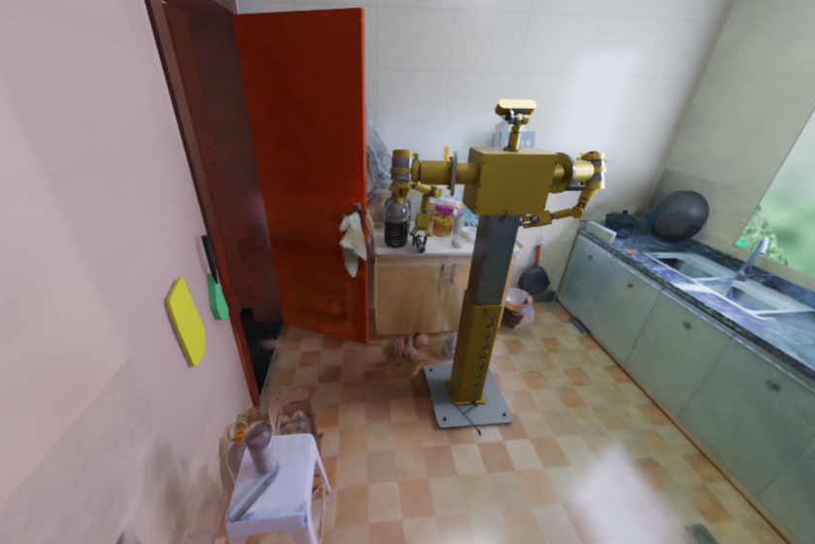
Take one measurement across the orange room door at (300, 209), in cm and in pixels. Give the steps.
Physical span ≈ 198.0 cm
Edges: (298, 10), (302, 328)
Span in the image = √((302 − 298)² + (328 − 10)²) = 318 px
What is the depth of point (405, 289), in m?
2.152
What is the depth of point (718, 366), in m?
1.573
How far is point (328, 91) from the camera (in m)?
1.589
